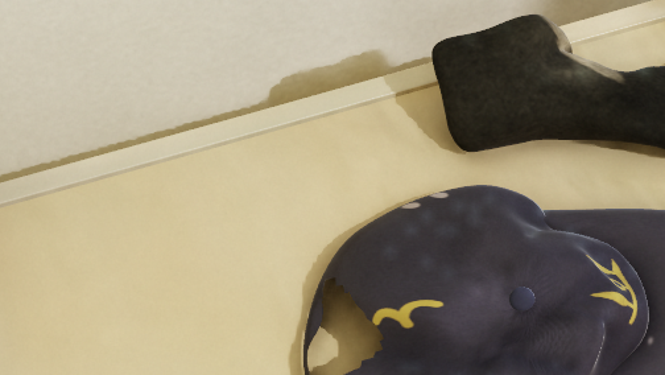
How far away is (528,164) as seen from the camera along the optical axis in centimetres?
134.0

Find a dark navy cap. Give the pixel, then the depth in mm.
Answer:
(473, 292), 1197 mm

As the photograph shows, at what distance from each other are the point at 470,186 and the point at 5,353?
30.5 cm

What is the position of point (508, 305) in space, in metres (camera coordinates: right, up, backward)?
(0.101, -0.068, -1.190)

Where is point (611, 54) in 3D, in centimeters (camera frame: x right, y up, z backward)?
(18.8, 8.9, -139.6)

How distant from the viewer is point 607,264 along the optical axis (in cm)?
123.3

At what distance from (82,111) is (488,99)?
0.320 meters

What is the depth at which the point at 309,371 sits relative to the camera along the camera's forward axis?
1230 millimetres

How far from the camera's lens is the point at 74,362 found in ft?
4.125

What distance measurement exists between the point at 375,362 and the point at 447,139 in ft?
0.687

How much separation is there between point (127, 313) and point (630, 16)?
1.328 feet

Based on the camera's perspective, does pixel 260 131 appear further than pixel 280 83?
No

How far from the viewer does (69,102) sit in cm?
146.4

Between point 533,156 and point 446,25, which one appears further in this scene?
point 446,25

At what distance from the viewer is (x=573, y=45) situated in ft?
4.595

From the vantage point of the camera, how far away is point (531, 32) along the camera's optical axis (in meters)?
1.329

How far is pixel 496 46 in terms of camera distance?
1327mm

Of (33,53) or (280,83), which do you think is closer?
(33,53)
